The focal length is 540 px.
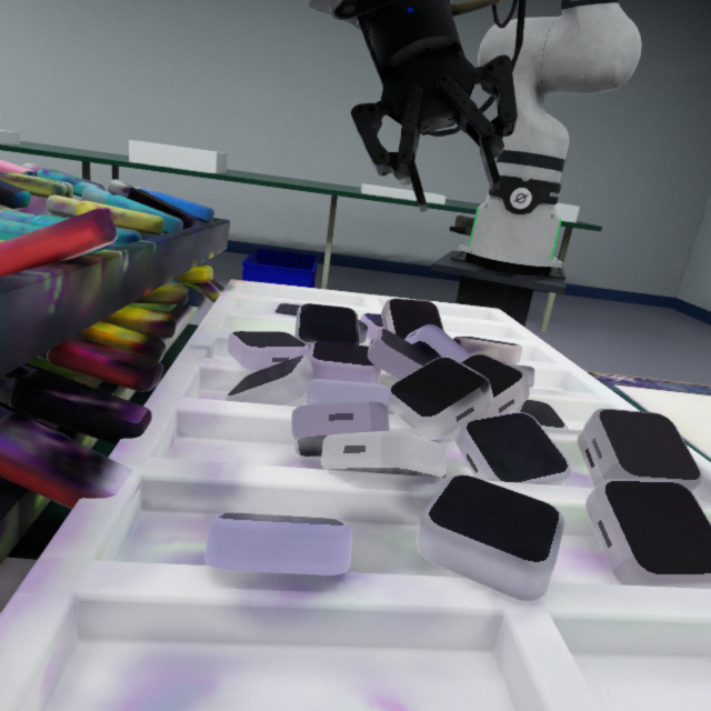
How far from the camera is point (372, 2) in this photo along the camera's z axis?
1.366 feet

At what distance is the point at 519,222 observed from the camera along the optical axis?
36.18 inches

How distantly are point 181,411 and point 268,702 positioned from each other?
0.165m

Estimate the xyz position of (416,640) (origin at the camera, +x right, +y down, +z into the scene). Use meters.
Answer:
(0.020, 0.094, 0.178)

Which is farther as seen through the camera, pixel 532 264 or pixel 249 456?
pixel 532 264

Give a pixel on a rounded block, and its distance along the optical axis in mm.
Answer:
[273,378], 313 mm

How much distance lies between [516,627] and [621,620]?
1.61 inches

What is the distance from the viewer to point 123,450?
24.1 centimetres

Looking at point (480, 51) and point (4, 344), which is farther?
point (480, 51)

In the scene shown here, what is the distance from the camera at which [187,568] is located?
0.584ft

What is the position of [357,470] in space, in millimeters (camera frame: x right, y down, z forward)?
(1, 53, 247)

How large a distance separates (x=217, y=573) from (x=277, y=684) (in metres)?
0.038

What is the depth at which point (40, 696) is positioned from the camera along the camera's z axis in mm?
142

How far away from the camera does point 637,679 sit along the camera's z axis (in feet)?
0.588

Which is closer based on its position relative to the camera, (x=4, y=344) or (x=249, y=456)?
(x=4, y=344)

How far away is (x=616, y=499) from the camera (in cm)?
23.4

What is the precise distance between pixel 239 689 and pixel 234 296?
0.423 metres

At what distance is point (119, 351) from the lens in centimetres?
31.5
